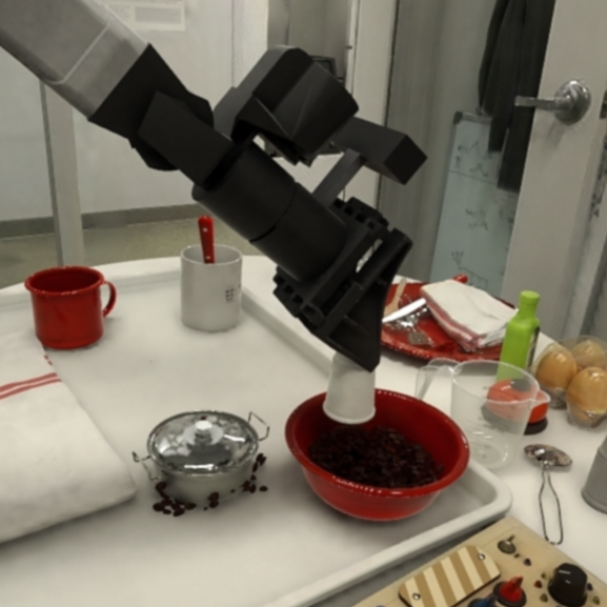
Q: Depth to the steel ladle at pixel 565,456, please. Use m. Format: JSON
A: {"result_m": 0.649}
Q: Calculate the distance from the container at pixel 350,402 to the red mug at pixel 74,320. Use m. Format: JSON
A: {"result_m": 0.397}
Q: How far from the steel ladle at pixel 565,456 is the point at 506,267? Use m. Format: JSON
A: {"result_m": 1.078}
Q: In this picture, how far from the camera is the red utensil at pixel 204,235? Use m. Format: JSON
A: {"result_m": 0.792}
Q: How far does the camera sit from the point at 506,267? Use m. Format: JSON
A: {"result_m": 1.666}
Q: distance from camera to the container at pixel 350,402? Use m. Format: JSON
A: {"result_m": 0.547}
